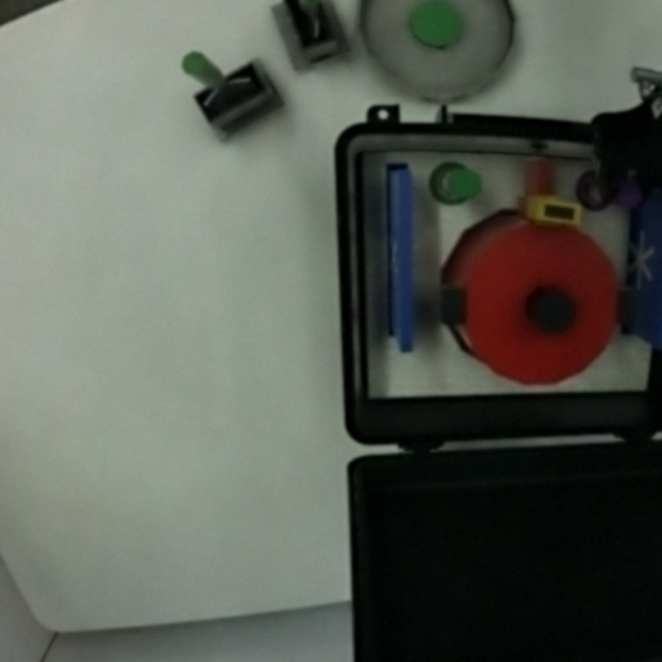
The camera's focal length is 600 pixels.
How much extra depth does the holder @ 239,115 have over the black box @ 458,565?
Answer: About 12.1 cm
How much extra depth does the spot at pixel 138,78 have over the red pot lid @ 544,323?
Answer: About 7.8 cm
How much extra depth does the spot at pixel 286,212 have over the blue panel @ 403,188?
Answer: About 10.4 cm
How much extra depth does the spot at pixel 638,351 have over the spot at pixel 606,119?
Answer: About 13.7 cm
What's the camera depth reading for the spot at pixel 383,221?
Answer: About 42.8 cm
